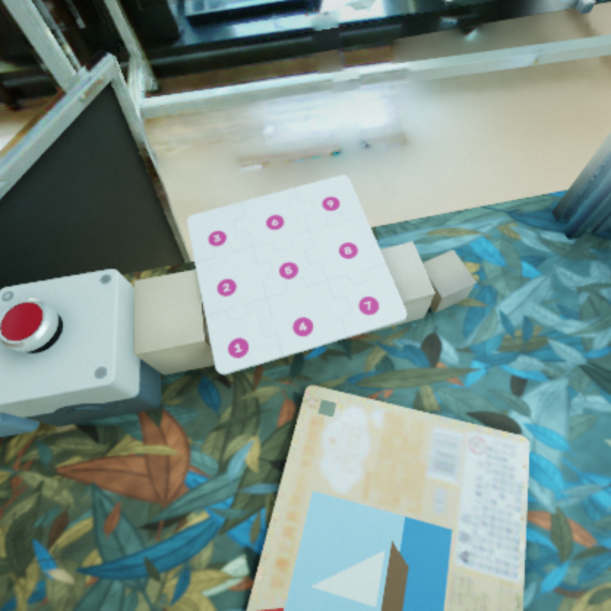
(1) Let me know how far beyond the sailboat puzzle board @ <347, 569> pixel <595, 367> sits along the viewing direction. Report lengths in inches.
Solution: Approx. 1.6 inches.
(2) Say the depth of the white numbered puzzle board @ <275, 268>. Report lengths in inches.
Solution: Approx. 10.8 inches.
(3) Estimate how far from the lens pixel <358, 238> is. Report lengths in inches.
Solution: Approx. 11.0 inches.
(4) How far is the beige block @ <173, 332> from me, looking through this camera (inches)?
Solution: Approx. 10.4 inches.
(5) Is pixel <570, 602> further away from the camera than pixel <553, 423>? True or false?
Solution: False.
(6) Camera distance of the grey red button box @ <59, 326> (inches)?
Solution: Approx. 9.7 inches.
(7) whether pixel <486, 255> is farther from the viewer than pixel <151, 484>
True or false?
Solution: True.
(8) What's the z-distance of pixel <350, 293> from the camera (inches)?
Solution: Approx. 10.4 inches.
